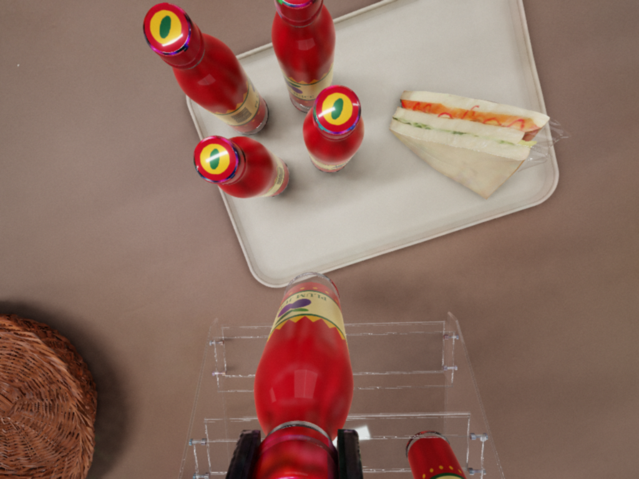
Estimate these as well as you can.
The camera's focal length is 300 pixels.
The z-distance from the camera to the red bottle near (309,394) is 0.118 m.
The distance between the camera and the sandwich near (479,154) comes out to 0.274 m.
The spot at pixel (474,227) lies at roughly 0.374 m from the camera.
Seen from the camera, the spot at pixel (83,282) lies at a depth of 0.391 m.
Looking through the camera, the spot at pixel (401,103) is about 0.341 m away.
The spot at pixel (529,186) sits 0.362 m from the camera.
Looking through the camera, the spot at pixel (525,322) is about 0.392 m away.
